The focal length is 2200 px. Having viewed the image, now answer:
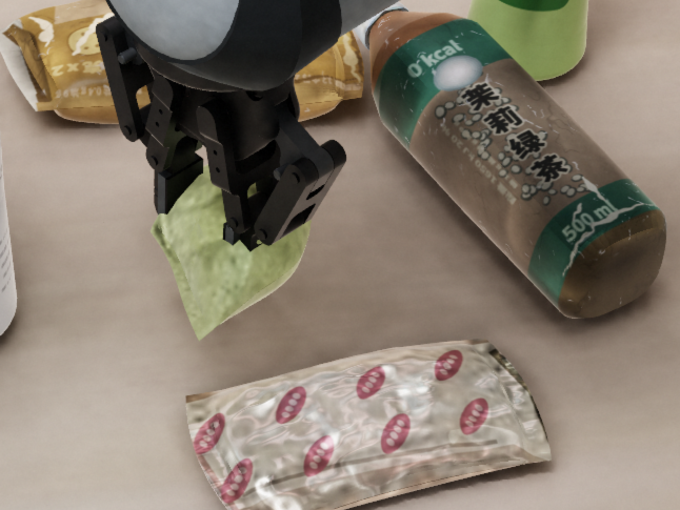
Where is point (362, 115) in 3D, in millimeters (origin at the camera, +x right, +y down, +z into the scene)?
(12, -74, 1169)

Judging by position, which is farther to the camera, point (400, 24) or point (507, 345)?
point (400, 24)

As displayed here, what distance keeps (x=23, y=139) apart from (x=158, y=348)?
16.3 centimetres

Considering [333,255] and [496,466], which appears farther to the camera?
[333,255]

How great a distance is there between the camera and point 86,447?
99.9cm

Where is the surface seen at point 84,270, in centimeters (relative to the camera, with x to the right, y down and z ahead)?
(-12.5, 0.8, 107.7)

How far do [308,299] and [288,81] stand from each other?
18.3 cm

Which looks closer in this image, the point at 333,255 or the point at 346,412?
the point at 346,412

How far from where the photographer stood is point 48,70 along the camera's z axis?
1138 millimetres

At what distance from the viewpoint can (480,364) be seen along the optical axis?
1022 mm

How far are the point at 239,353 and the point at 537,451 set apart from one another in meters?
0.15

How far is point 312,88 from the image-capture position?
1.14 meters

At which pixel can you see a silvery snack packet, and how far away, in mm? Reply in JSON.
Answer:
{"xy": [452, 408], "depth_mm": 995}

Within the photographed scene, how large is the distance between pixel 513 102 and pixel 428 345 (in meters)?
0.14

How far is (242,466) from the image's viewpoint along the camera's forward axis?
0.97 metres

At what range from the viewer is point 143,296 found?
1.07 metres

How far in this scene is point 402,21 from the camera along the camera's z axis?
1137mm

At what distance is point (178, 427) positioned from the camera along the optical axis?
101.0cm
